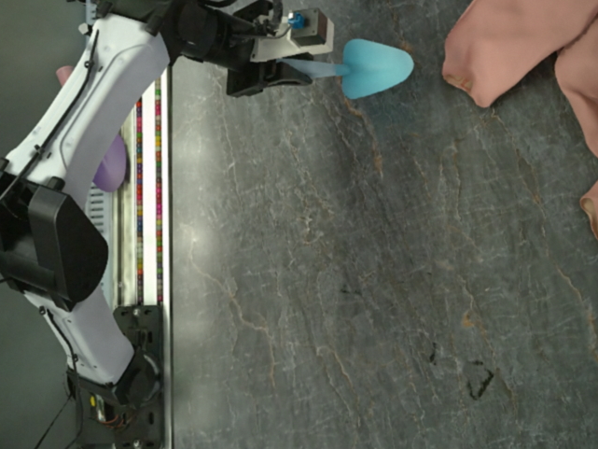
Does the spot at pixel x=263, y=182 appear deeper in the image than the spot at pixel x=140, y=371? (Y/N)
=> Y
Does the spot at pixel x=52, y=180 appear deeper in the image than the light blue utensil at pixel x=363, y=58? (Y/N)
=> N
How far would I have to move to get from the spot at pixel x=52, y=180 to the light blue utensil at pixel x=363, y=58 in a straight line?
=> It's about 429 mm.
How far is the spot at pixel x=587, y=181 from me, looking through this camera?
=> Its depth is about 850 mm.
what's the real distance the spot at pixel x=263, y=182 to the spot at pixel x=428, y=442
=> roughly 410 mm
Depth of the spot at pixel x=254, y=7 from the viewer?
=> 759 mm.
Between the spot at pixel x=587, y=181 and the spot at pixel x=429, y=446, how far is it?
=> About 394 mm apart.
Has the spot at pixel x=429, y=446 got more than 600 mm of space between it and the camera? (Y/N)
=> Y
